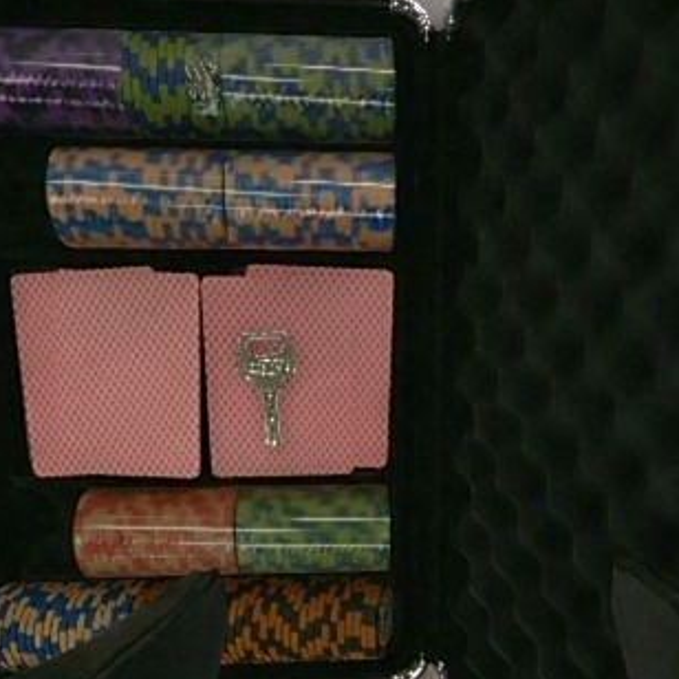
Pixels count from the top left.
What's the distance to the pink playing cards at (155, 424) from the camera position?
347 mm
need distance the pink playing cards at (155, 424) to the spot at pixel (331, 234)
113 mm
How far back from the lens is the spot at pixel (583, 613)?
261 mm
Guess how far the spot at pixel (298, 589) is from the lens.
347 mm
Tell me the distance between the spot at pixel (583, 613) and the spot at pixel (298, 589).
137 mm
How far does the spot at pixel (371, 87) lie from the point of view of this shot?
317 mm
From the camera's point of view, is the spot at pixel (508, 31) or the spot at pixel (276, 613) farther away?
the spot at pixel (276, 613)
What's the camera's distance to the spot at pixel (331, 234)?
327 mm
